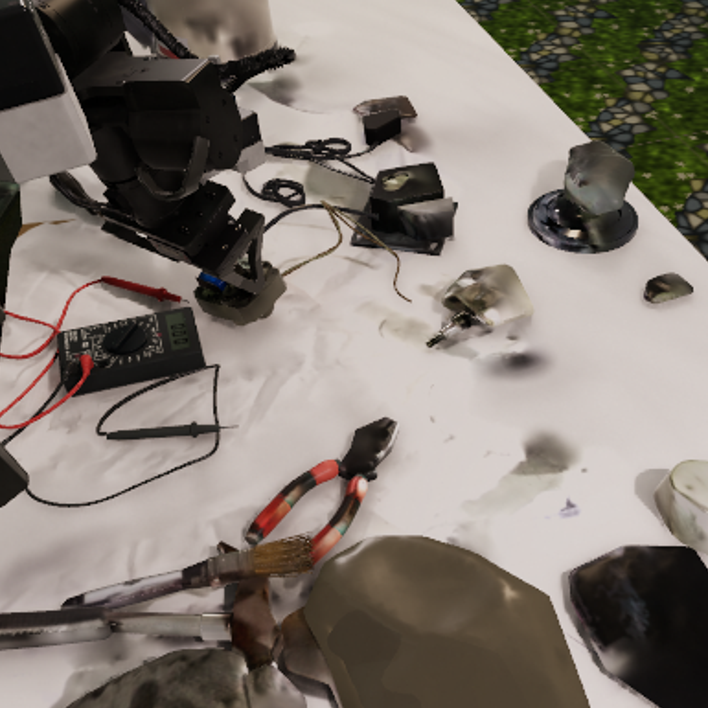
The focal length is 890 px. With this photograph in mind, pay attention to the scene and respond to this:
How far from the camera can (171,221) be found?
0.779m

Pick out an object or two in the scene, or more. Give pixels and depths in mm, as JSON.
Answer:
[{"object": "black digital multimeter", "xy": [164, 355], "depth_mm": 834}, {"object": "flat olive-brown slab", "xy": [414, 690], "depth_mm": 556}, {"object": "red handled pliers", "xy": [374, 451], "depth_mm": 738}, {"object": "flat black slab", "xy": [683, 644], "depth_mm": 574}]

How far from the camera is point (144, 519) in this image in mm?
721

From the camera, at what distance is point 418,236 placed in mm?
973

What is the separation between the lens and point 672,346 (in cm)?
82.3

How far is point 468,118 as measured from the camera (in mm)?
1182

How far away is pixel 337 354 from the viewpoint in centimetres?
85.3

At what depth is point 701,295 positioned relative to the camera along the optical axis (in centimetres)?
87.8

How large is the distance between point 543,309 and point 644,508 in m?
0.264

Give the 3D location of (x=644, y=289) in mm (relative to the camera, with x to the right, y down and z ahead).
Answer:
(297, -66, 891)

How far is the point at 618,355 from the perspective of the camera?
819 mm

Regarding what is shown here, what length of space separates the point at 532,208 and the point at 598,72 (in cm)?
149.0

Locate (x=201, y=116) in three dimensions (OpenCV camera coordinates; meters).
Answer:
(-0.101, -0.161, 0.669)

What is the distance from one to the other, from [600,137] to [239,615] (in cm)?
173.0
